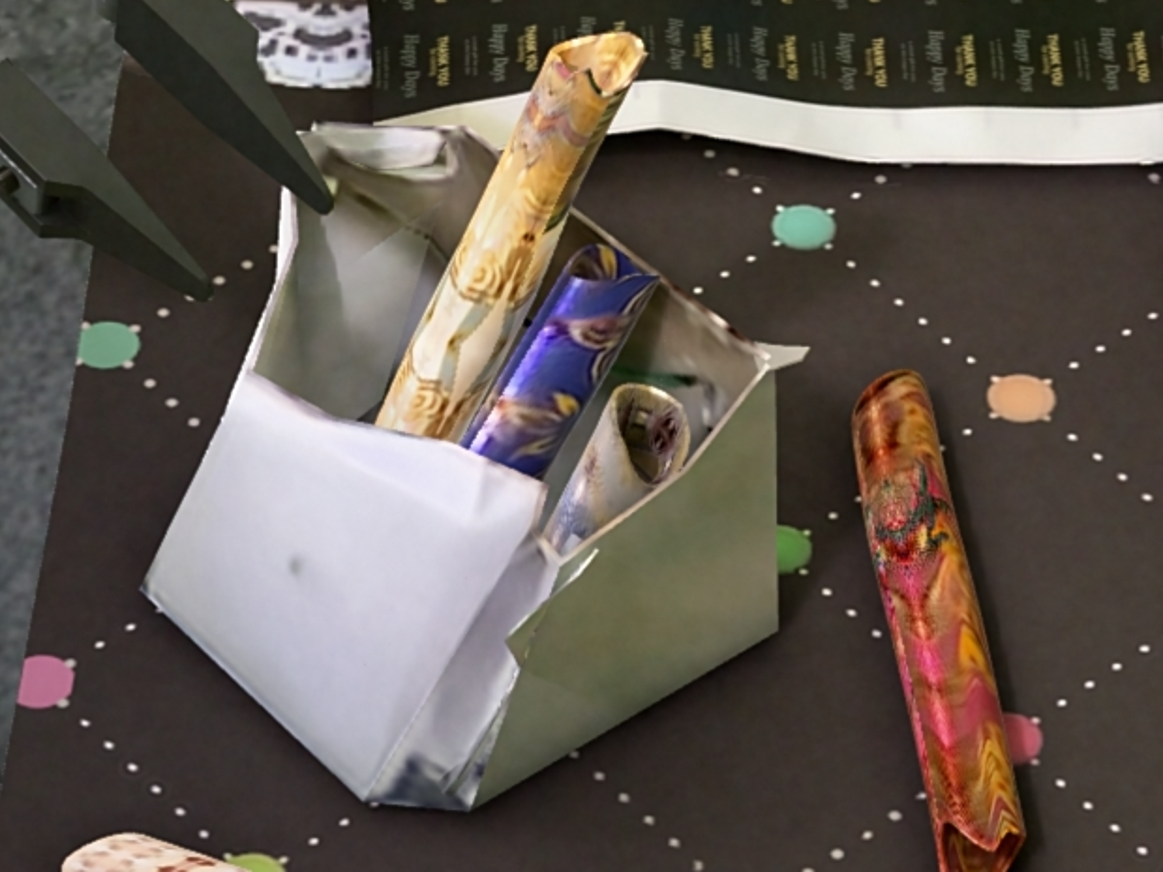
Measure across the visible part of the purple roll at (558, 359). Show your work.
Real size ≈ 1.8 cm
Opposite edges: (523, 338), (601, 384)
Size in the image = √((601 - 523)² + (384 - 338)²) = 91 px
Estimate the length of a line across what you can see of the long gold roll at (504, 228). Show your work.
Real size ≈ 1.8 cm
Opposite edges: (474, 214), (552, 252)
Size in the image = √((552 - 474)² + (252 - 214)²) = 87 px
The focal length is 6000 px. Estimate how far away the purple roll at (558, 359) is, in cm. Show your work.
Distance from the camera = focal length · real size / size in the image = 6000 · 1.8 / 91 = 118.7 cm
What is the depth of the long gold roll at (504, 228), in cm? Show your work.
Distance from the camera = focal length · real size / size in the image = 6000 · 1.8 / 87 = 124.1 cm
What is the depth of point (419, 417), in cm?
120.5
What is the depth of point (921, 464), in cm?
122.4
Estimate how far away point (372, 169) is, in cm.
120.9
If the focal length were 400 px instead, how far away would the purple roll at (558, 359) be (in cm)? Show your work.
Distance from the camera = focal length · real size / size in the image = 400 · 1.8 / 91 = 7.9 cm
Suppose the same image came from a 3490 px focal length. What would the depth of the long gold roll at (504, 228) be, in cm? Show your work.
Distance from the camera = focal length · real size / size in the image = 3490 · 1.8 / 87 = 72.2 cm
